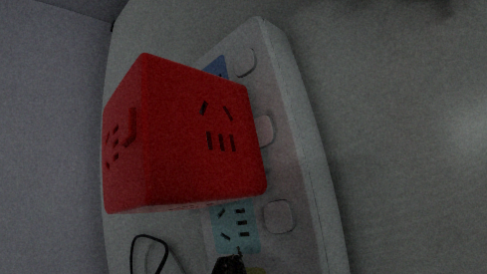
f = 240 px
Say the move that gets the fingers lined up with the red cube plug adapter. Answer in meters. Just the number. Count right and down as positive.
-0.022, -0.065
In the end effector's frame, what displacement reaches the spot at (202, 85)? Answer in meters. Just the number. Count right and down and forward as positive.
-0.010, -0.068, +0.038
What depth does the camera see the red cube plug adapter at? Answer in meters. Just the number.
0.084
